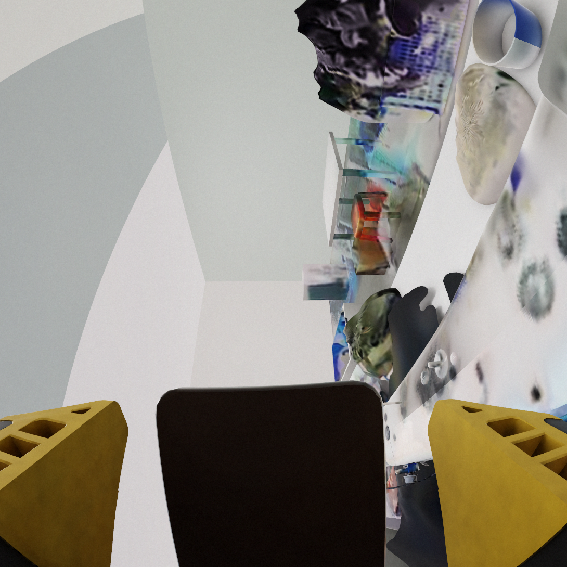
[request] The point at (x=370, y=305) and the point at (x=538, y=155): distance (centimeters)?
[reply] approx. 86.1 centimeters
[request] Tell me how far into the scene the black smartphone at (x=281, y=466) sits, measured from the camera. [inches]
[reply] approx. 3.8 inches
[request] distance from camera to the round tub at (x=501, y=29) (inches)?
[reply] approx. 12.6 inches
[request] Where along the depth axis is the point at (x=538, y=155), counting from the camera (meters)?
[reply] approx. 0.114 meters
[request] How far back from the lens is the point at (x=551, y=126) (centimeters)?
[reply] approx. 10.1 centimeters
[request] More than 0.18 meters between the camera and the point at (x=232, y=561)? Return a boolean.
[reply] false
